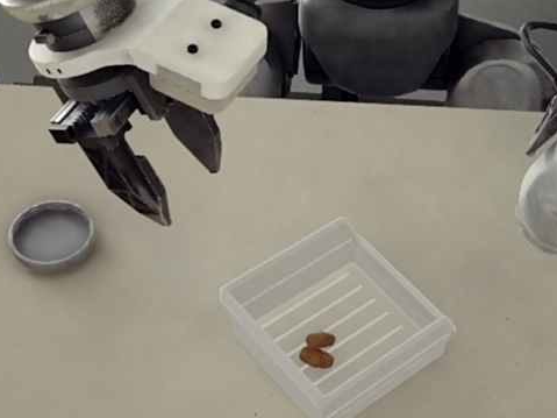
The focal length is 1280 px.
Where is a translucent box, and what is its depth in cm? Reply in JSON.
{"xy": [329, 297], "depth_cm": 78.1}
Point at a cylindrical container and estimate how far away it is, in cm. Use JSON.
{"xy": [550, 218], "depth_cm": 65.8}
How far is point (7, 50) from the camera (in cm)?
204.4
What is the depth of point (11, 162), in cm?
84.1
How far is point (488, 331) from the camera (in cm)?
77.5
